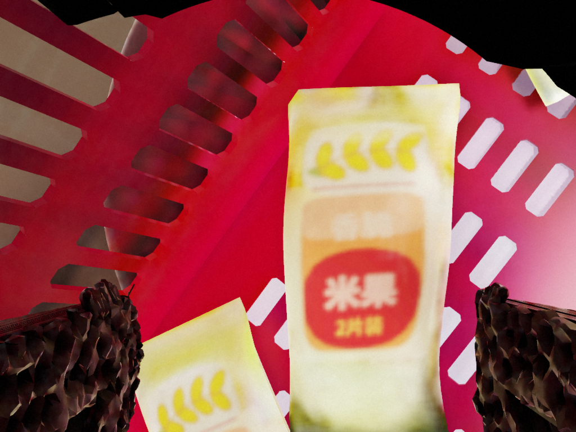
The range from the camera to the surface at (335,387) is 16.4 centimeters.
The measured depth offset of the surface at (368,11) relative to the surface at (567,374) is 11.4 centimeters.
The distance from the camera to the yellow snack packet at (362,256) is 16.2 centimeters.
